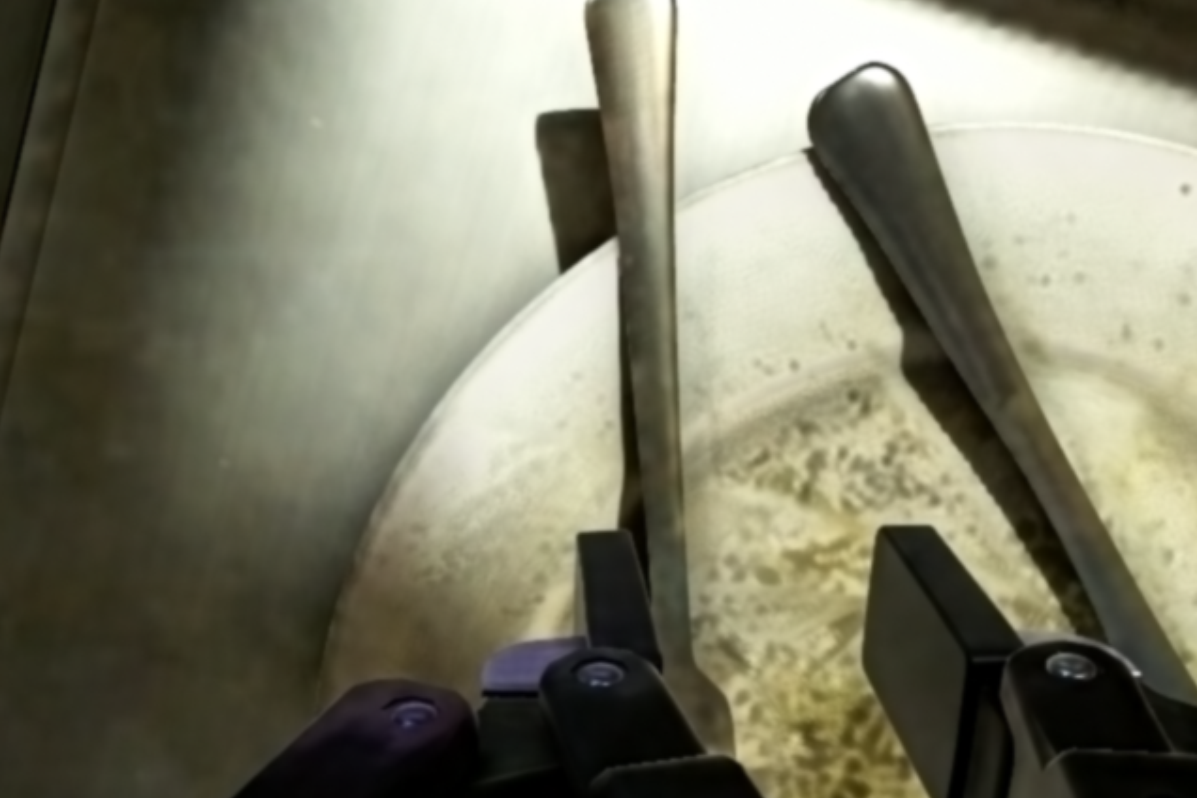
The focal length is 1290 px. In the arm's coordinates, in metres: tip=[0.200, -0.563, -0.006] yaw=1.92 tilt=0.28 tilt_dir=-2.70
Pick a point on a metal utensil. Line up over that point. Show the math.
Metal utensil: at (648, 34)
Where the gripper would land: (673, 515)
Error right in the picture ≈ -0.005 m
Error up in the picture ≈ 0.092 m
Picture right, in the arm's axes = (cos(yaw), sin(yaw)) = (cos(1.92), sin(1.92)) = (-0.342, 0.940)
Picture up, in the arm's axes = (-sin(yaw), cos(yaw)) = (-0.940, -0.342)
Move = error right × picture right + error up × picture up = -0.005 × (-0.342, 0.940) + 0.092 × (-0.940, -0.342) = (-0.085, -0.036) m
New position = tip + move = (0.200, -0.563) + (-0.085, -0.036) = (0.115, -0.599) m
Length of the move = √((-0.085)² + (-0.036)²) = 0.092 m
Lined up before moving (within 0.02 m)? 0.092 ≥ 0.02, so no
